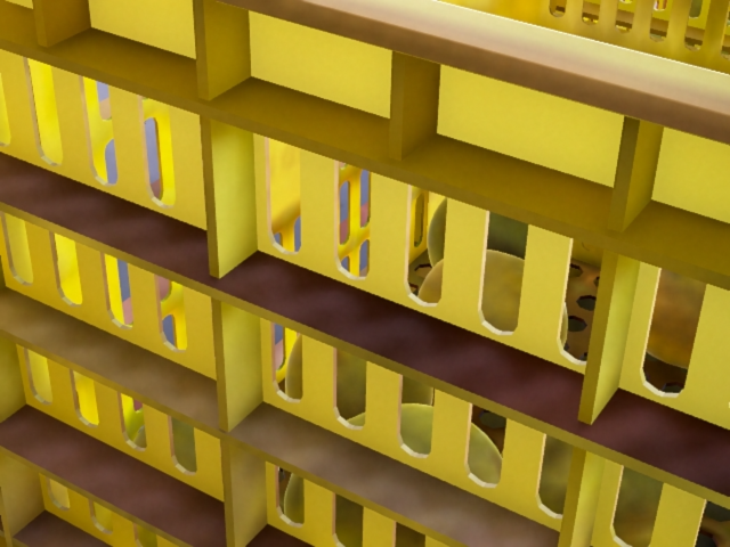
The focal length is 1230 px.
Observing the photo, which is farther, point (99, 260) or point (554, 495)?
point (554, 495)

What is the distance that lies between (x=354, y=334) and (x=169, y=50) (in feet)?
0.21

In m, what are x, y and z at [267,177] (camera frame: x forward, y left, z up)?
(0.237, 0.019, 0.019)

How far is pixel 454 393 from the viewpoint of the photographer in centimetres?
21.5

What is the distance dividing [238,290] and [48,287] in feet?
0.26

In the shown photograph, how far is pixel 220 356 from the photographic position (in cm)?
25.1

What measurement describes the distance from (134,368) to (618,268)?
12.9 cm

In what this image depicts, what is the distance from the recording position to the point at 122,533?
330 mm

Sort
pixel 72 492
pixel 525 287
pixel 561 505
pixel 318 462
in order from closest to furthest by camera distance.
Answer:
pixel 525 287 < pixel 318 462 < pixel 72 492 < pixel 561 505

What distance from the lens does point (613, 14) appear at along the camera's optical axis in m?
0.53

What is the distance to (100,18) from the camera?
0.24 metres

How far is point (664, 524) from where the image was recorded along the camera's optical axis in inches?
8.83

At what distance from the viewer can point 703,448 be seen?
0.663 ft

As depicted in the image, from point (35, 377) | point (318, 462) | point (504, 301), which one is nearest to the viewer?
point (318, 462)

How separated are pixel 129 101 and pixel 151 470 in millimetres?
102

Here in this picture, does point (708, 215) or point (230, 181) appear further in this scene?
point (230, 181)

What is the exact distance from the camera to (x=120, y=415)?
304 mm

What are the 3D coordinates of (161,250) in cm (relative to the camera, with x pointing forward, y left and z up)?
(24.7, 4.1, 0.5)

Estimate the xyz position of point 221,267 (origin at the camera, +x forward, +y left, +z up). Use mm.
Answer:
(239, 28, 1)

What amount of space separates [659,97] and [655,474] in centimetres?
6.4

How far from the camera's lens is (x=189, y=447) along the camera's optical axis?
0.41 m

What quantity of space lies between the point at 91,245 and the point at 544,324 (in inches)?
3.72

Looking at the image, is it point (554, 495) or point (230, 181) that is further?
point (554, 495)
